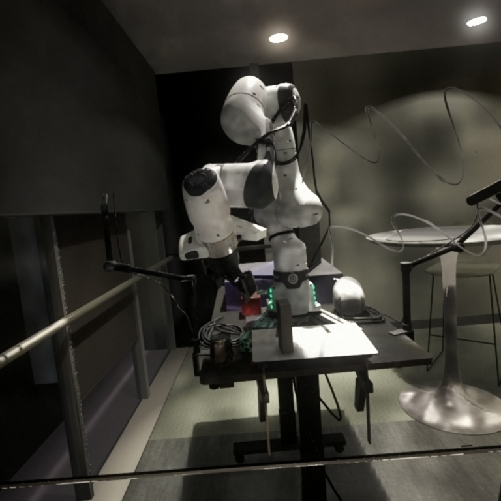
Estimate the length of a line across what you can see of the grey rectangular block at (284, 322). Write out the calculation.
Real size ≈ 13.1 cm
Opposite edges: (283, 299), (286, 353)
Apparent size = √((286 - 283)² + (353 - 299)²) = 54 px
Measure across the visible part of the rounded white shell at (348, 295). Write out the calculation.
Real size ≈ 11.1 cm
Opposite edges: (332, 295), (364, 295)
Apparent size = 364 - 332 = 32 px
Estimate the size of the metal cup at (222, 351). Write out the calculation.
Real size ≈ 9.2 cm
Opposite edges: (222, 332), (222, 366)
Apparent size = 366 - 332 = 34 px
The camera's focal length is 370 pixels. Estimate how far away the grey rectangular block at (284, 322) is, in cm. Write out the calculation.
Distance = focal length × real size / apparent size = 370 × 13.1 / 54 = 89.8 cm
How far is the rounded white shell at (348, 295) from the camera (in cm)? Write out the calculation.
Distance = focal length × real size / apparent size = 370 × 11.1 / 32 = 128.3 cm
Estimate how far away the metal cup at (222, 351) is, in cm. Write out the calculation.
Distance = focal length × real size / apparent size = 370 × 9.2 / 34 = 100.1 cm
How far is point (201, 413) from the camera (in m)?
2.453
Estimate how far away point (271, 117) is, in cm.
105.7
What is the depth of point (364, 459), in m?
0.604
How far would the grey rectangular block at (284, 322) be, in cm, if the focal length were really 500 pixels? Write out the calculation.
Distance = focal length × real size / apparent size = 500 × 13.1 / 54 = 121.3 cm
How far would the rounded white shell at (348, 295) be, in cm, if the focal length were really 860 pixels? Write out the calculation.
Distance = focal length × real size / apparent size = 860 × 11.1 / 32 = 298.3 cm
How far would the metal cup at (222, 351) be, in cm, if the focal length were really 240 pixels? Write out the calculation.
Distance = focal length × real size / apparent size = 240 × 9.2 / 34 = 64.9 cm
